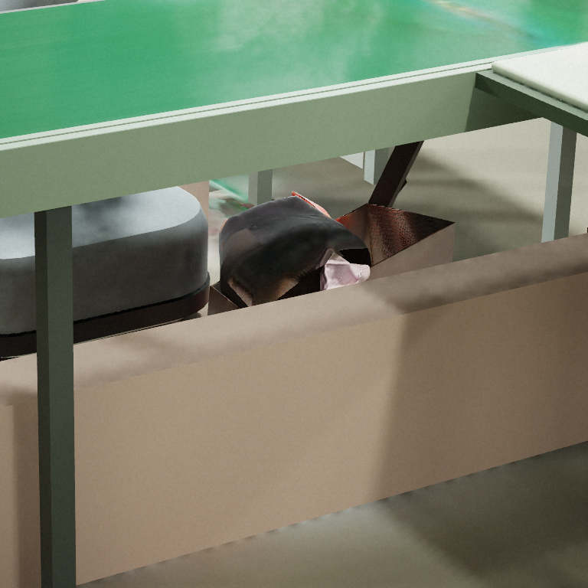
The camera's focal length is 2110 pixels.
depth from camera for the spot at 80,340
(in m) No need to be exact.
4.0 metres.
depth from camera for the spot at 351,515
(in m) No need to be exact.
3.6 metres.
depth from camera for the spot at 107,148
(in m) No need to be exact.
3.0 metres.
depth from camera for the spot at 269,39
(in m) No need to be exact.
3.5 metres.
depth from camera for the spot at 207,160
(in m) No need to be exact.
3.1 metres.
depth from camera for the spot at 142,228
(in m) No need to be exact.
4.1 metres.
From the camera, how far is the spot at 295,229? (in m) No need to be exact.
4.0 metres.
